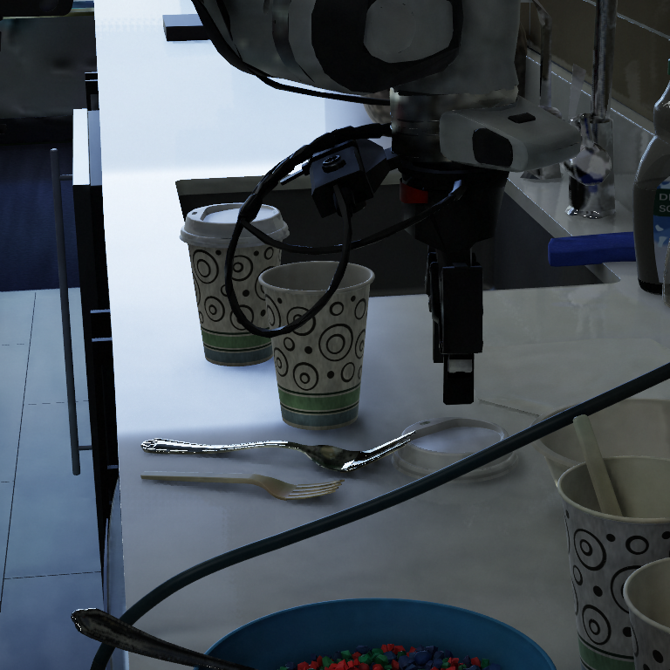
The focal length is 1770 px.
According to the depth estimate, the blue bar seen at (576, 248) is 1.8 metres from the camera.
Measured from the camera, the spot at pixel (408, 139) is 1.2 metres away.
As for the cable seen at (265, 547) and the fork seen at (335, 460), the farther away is the fork.
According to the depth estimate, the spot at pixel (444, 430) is 1.3 metres from the camera.
